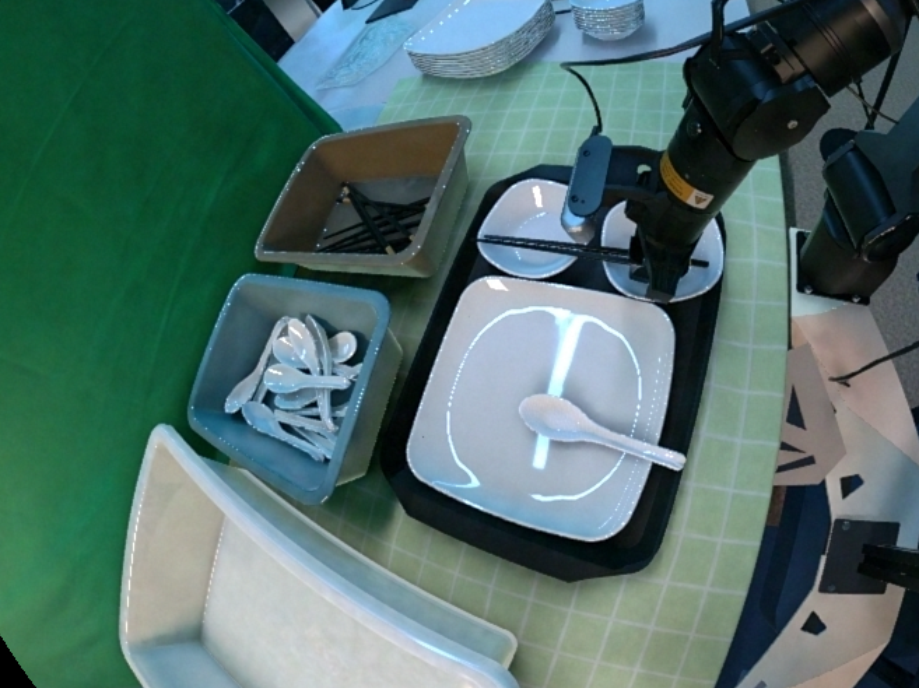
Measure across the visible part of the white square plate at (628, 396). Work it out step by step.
Physical size ≈ 24.1 cm
Edge pixels: (508, 520), (581, 288)
Size in pixels = sqrt((581 - 508)^2 + (520 - 288)^2) = 243 px
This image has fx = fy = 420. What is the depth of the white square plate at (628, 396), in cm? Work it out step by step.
Distance = focal length * physical size / size in pixels = 420 * 24.1 / 243 = 41.7 cm
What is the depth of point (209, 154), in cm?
44.0
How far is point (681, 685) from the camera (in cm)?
26.7
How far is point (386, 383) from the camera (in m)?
0.452
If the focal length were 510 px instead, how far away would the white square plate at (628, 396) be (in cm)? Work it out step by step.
Distance = focal length * physical size / size in pixels = 510 * 24.1 / 243 = 50.6 cm
